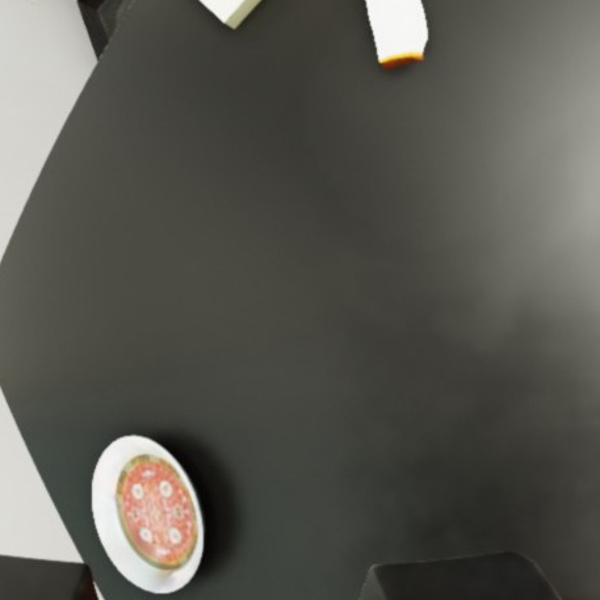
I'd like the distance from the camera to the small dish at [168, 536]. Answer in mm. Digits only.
246
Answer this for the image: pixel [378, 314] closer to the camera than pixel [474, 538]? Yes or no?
No.
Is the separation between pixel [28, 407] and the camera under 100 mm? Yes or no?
No.
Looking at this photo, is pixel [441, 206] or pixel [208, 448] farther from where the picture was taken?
pixel [208, 448]
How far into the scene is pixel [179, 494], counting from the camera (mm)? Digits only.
244
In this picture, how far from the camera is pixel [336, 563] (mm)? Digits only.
200
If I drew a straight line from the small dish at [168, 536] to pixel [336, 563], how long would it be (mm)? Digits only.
97
